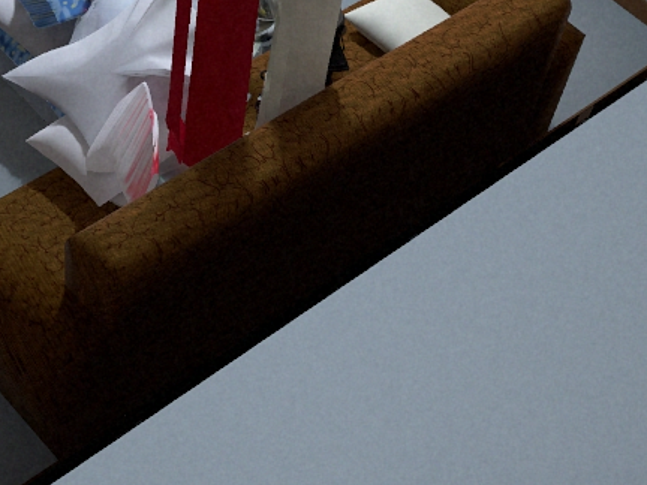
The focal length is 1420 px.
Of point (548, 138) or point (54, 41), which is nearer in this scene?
point (54, 41)

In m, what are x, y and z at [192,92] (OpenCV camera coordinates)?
(-0.374, -0.430, 4.038)

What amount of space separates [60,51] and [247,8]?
876 mm

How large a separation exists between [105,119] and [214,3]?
0.619 m

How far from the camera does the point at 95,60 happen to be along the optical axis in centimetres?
426.5

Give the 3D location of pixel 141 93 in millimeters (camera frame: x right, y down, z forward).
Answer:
(-530, -434, 4107)

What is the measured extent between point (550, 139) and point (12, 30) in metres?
1.920

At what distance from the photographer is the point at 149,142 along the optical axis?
4.093 metres

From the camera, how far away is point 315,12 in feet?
12.762

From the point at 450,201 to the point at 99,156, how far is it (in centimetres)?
126.5

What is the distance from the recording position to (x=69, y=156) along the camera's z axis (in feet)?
13.884

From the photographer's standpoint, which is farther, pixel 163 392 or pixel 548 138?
pixel 548 138

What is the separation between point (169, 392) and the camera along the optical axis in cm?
419.4

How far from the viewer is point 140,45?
4.241 m

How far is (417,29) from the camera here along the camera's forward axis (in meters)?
4.783

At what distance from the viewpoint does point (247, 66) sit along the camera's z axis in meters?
3.825

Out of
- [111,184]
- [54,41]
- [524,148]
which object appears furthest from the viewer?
[524,148]

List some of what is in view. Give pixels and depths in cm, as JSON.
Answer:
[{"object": "white pillow", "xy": [114, 144], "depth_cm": 411.4}]
